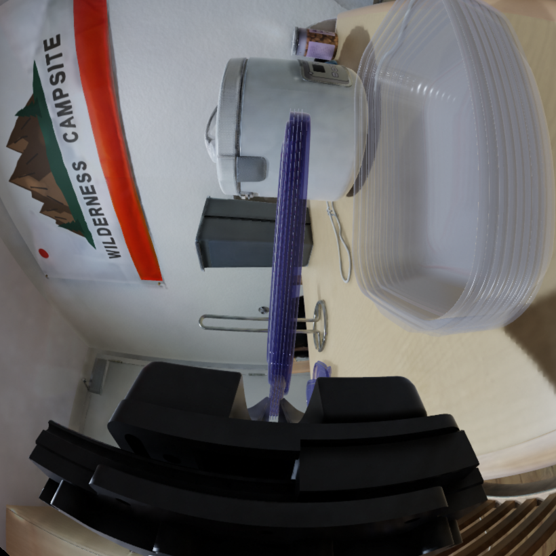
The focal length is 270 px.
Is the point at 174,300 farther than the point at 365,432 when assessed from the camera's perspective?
Yes

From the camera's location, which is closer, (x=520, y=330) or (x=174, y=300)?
(x=520, y=330)

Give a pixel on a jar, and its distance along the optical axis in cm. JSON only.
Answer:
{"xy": [302, 45], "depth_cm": 50.3}

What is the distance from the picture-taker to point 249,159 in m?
0.361

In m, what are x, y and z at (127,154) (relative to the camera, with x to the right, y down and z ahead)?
(-0.545, -0.439, 0.812)

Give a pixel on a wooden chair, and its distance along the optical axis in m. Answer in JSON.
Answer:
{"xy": [492, 488], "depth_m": 0.268}

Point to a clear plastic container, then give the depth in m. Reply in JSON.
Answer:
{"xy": [453, 231], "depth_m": 0.154}

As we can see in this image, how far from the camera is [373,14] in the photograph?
287 millimetres

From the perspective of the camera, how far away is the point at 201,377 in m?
0.046

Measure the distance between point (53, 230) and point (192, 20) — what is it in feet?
3.815

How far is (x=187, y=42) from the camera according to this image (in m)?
0.542

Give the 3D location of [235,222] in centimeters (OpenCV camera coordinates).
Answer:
(-13.4, -17.3, 83.9)

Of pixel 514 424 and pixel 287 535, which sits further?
pixel 514 424

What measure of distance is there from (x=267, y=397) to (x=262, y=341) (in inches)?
71.14

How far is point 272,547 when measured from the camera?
2.8 centimetres

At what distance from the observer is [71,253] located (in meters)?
1.173

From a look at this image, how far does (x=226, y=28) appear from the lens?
1.707 feet

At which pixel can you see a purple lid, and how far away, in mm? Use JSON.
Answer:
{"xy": [298, 247], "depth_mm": 140}

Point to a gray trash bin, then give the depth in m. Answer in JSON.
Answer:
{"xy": [236, 231], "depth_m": 0.818}

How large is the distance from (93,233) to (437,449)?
1.400 m

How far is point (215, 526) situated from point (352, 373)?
0.463 meters

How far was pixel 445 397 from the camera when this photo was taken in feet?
0.646
